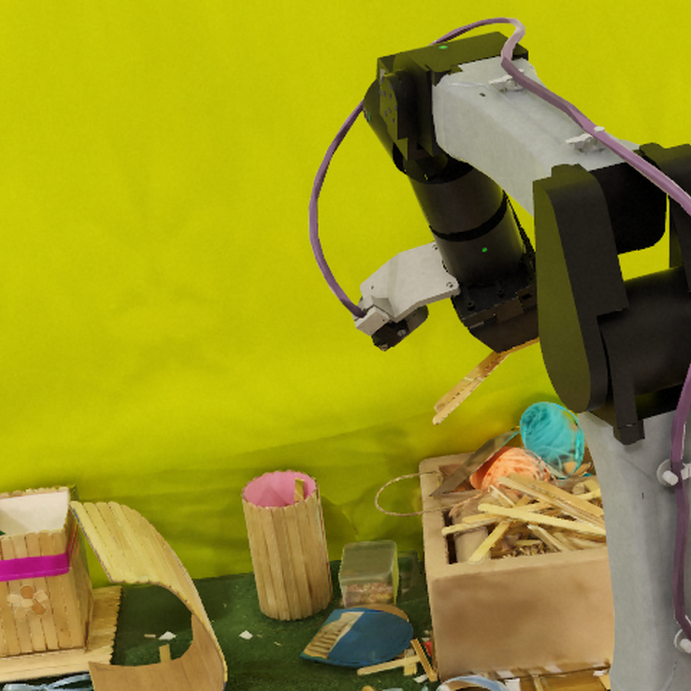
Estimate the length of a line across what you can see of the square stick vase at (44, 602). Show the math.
True size: about 15.7 cm
Edge pixels: (43, 677), (48, 488)
Apparent size = sqrt((48 - 43)^2 + (677 - 488)^2) = 189 px
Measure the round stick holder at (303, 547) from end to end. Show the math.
True size: about 12.5 cm
Edge pixels: (276, 470), (301, 618)
Apparent size = sqrt((301 - 276)^2 + (618 - 470)^2) = 150 px
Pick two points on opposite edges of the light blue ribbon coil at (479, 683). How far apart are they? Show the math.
True size: about 4.5 cm
Edge pixels: (443, 683), (502, 683)
Apparent size = 502 - 443 = 59 px
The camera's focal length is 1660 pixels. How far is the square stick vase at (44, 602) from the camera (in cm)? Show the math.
Distance = focal length * true size / apparent size = 1660 * 15.7 / 189 = 137.9 cm
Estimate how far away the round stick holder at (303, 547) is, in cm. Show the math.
Distance = focal length * true size / apparent size = 1660 * 12.5 / 150 = 138.3 cm
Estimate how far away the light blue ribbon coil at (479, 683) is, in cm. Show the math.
Distance = focal length * true size / apparent size = 1660 * 4.5 / 59 = 126.6 cm
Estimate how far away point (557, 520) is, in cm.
127.9
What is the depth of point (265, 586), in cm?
137.4
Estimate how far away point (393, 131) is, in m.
1.061
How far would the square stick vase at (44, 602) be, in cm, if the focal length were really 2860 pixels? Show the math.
Distance = focal length * true size / apparent size = 2860 * 15.7 / 189 = 237.6 cm
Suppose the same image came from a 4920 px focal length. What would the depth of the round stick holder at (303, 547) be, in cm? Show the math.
Distance = focal length * true size / apparent size = 4920 * 12.5 / 150 = 410.0 cm
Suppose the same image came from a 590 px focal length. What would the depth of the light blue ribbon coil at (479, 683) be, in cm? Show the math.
Distance = focal length * true size / apparent size = 590 * 4.5 / 59 = 45.0 cm
